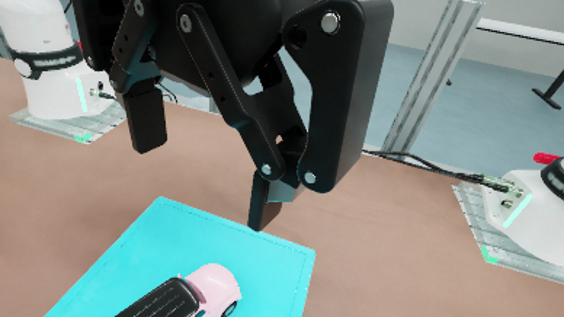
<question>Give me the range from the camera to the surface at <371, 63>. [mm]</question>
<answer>84</answer>
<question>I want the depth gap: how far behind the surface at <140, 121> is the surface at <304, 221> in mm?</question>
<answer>370</answer>
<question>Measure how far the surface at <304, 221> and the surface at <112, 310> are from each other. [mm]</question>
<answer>343</answer>
